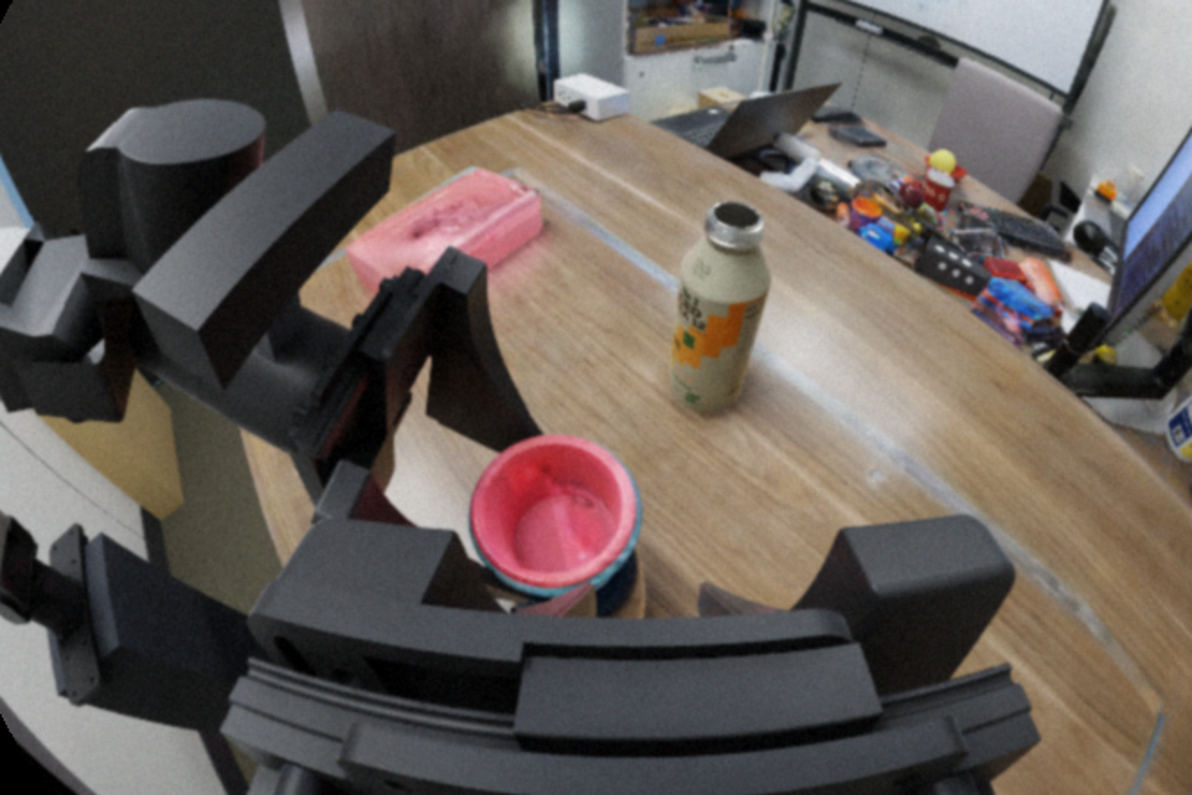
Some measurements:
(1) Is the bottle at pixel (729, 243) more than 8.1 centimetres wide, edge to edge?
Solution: No
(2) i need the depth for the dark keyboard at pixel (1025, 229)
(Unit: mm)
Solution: 915 millimetres
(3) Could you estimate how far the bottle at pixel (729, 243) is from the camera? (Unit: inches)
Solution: 12.5 inches
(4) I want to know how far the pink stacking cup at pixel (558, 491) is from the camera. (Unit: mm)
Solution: 253 millimetres
